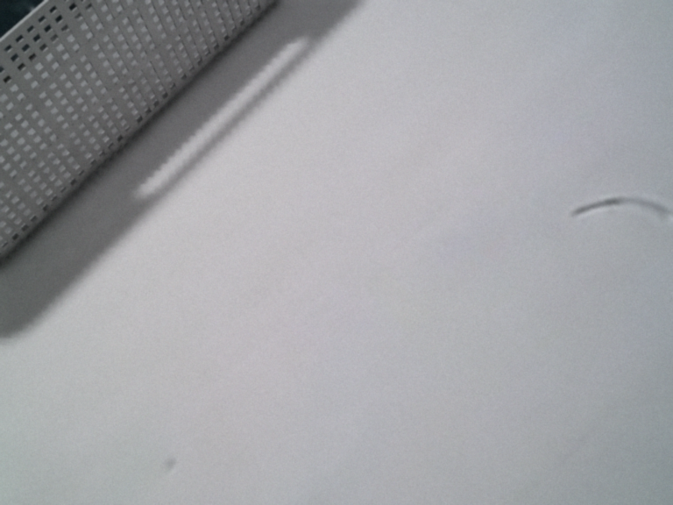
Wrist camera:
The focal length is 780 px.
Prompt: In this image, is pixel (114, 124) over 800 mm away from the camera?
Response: no

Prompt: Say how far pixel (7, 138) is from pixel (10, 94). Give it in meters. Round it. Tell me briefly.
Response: From pixel (7, 138) to pixel (10, 94) it is 0.02 m.

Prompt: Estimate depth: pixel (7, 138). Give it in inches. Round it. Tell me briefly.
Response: The z-distance from the camera to pixel (7, 138) is 13 in.

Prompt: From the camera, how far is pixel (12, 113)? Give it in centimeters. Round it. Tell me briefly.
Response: Pixel (12, 113) has a depth from the camera of 32 cm.

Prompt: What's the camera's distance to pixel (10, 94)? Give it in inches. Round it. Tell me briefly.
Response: Relative to the camera, pixel (10, 94) sits at a depth of 12 in.

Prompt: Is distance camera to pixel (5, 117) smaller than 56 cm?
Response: yes

